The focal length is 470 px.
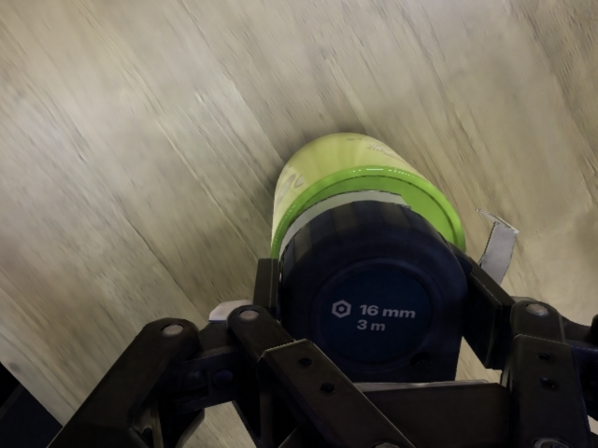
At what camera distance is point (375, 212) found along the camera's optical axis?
0.144 metres

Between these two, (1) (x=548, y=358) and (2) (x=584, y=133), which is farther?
(2) (x=584, y=133)

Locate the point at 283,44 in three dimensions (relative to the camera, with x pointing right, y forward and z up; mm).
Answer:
(-9, 259, 100)

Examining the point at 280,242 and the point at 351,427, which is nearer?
the point at 351,427

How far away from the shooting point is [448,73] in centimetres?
26.6

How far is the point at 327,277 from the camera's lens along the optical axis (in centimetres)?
13.9

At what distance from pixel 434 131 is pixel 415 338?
163 mm

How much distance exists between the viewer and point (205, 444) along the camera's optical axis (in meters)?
0.346

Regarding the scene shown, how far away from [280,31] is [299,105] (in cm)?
4.1

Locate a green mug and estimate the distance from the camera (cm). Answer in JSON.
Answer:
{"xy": [353, 162], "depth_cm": 19.3}

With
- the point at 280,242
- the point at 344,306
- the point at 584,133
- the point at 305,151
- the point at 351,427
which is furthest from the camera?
the point at 584,133

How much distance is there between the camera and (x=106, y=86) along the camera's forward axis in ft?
0.866

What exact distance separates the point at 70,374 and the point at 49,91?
0.628ft

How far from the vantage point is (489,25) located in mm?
258

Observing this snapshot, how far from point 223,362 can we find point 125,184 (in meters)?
0.198

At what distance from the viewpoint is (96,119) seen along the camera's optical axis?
0.270m

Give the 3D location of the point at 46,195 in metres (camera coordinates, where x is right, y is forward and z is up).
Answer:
(-0.154, 0.283, 0.017)

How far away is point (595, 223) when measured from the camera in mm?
297
